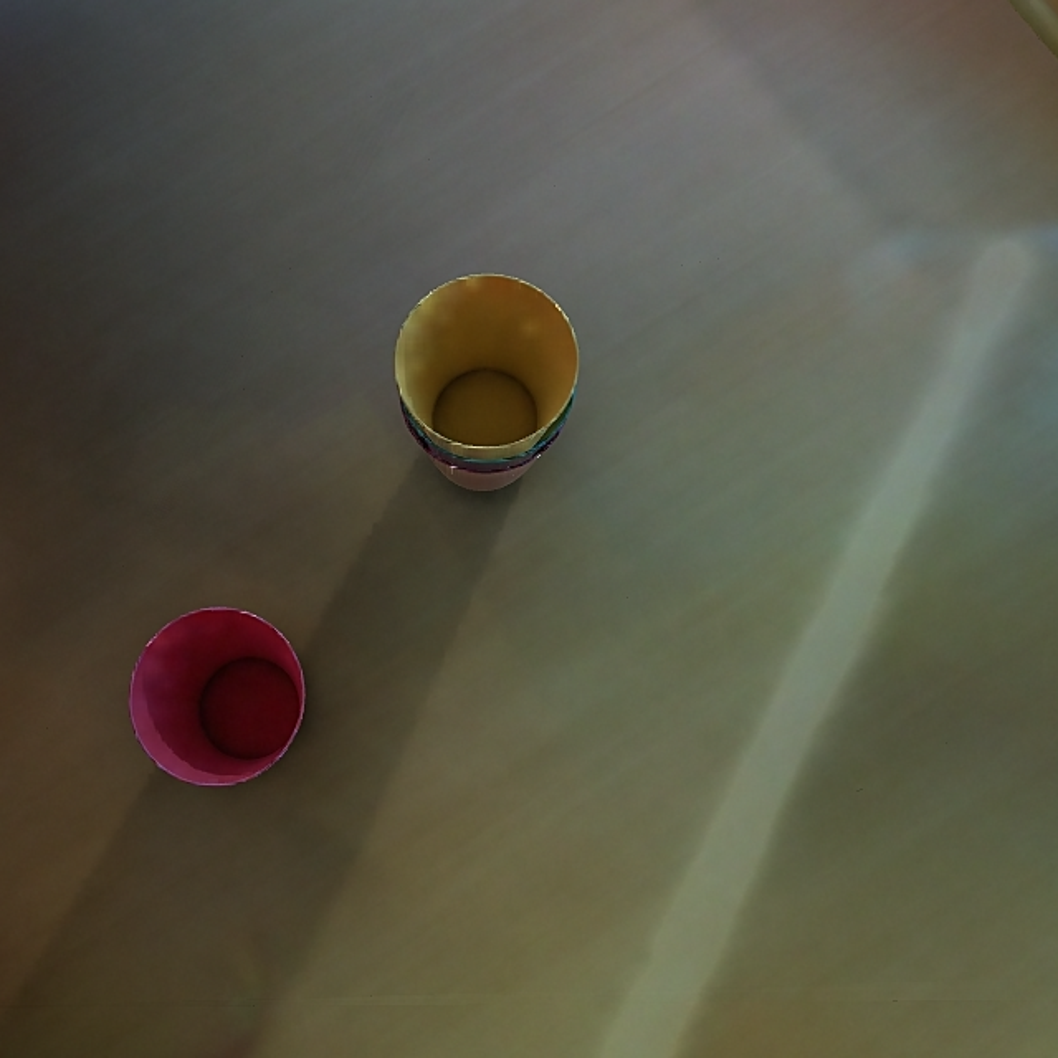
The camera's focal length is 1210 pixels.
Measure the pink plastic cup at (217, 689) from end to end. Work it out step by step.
Physical span ≈ 7.7 cm
Opposite edges: (217, 607), (217, 786)
Apparent span = 786 - 607 = 179 px
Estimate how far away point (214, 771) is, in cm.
54.2
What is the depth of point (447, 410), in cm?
57.9
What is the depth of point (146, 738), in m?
0.520
